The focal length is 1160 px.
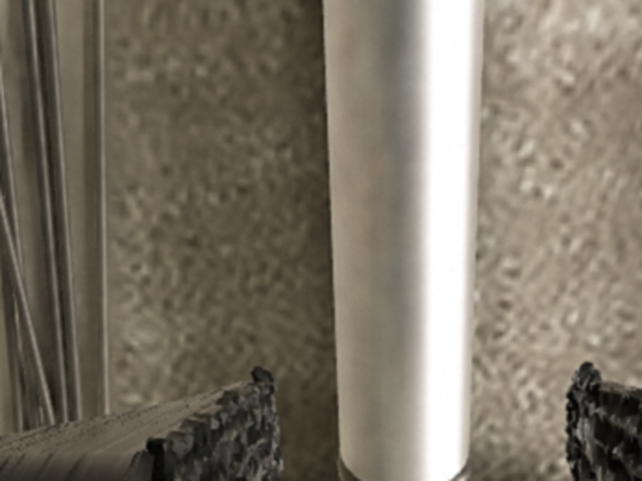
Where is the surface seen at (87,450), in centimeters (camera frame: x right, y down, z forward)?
(-2.0, 1.8, 10.1)

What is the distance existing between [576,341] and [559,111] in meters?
0.048

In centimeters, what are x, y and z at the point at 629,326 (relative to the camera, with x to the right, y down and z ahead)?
(5.8, 1.6, 21.6)

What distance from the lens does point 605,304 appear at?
213 millimetres

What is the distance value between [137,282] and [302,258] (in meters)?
0.030

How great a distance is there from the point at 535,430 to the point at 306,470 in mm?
47

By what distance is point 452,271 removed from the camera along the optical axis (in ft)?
0.596

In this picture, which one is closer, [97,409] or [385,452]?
[385,452]

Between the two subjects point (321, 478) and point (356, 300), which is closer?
point (356, 300)

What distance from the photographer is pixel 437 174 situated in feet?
0.564

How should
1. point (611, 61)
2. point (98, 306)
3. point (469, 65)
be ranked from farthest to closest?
point (98, 306), point (611, 61), point (469, 65)

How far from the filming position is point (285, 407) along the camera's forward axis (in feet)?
0.739

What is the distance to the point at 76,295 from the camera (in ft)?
0.697

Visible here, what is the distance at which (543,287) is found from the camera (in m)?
0.211

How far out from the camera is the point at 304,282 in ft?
0.692

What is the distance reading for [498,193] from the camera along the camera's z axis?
20.2 cm

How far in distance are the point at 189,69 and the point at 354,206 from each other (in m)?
0.037
